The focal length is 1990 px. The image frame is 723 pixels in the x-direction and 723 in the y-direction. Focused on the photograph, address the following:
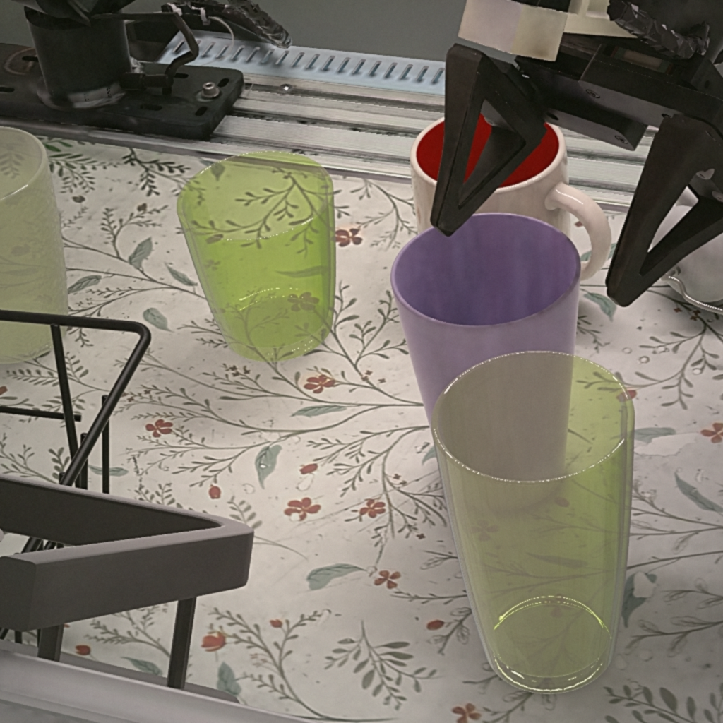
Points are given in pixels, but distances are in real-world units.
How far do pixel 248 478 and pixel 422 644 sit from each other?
150 mm

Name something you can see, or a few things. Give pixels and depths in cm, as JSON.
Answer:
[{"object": "short green clear cup", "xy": [264, 277], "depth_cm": 103.7}, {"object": "black dish rack", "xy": [102, 419], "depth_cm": 87.9}, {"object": "tall green clear cup", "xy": [536, 478], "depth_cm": 88.8}]

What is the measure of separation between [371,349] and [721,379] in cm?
19.0

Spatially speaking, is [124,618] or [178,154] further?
[178,154]

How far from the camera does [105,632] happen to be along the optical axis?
3.104ft

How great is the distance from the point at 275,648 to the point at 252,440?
5.81 inches

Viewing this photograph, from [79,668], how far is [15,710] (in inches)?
0.56

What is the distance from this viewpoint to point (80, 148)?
1278mm

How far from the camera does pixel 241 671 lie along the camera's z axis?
0.917 meters

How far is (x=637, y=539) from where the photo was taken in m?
0.954

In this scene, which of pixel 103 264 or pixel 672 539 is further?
pixel 103 264

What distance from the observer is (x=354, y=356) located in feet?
3.556

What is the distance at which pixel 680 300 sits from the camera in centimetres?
109.0

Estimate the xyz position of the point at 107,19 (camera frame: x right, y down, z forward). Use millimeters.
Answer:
(-162, -218, 1267)

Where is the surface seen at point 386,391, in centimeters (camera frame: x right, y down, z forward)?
(1.3, 1.6, 105.8)

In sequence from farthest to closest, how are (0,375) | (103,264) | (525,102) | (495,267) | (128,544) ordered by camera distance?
1. (103,264)
2. (0,375)
3. (495,267)
4. (525,102)
5. (128,544)

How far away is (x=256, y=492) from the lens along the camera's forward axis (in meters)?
1.009

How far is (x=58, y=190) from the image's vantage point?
1.243 m
